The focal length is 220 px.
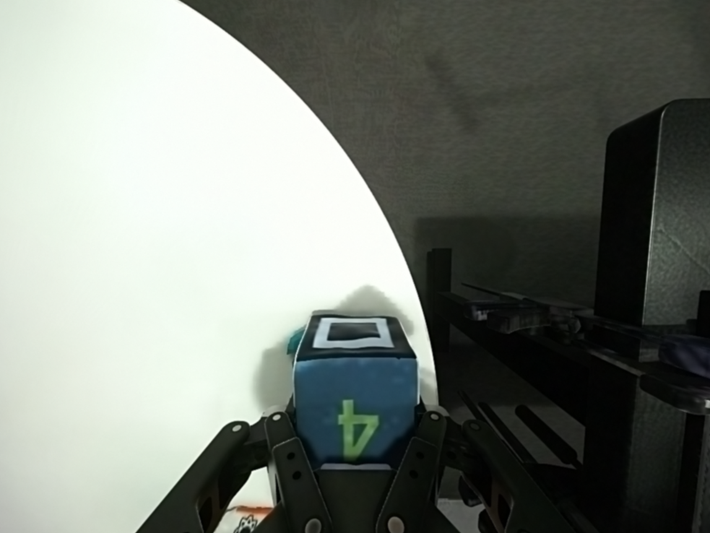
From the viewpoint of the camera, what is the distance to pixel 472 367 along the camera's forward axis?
95.8 cm

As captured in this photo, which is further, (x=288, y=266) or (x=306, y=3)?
(x=306, y=3)

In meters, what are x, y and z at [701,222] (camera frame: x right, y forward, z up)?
(0.274, 0.168, 0.034)

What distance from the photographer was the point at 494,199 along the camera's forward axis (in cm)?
92.7

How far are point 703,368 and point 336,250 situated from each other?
0.854 ft

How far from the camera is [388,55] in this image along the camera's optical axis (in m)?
0.92

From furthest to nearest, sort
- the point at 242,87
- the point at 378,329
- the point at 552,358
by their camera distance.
1. the point at 552,358
2. the point at 242,87
3. the point at 378,329

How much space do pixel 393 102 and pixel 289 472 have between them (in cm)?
115.6

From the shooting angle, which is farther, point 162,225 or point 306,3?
point 306,3

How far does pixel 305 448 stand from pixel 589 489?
1.000ft

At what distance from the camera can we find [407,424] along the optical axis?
0.405 ft

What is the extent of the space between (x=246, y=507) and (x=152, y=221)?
1.031 ft

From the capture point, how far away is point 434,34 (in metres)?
0.91

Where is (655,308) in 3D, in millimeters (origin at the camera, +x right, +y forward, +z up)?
(245, 172, -35)

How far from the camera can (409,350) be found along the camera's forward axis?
0.429ft

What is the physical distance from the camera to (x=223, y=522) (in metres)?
0.21

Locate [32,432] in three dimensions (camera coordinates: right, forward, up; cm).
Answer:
(-33.5, 22.6, -17.4)

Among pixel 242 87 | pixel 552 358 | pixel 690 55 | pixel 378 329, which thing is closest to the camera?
pixel 378 329

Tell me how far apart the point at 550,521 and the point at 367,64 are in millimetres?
1258

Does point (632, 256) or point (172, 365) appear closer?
point (632, 256)

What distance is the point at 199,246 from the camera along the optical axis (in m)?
0.22

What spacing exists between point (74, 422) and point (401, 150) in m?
1.08

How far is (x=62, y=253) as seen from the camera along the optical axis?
0.22 meters
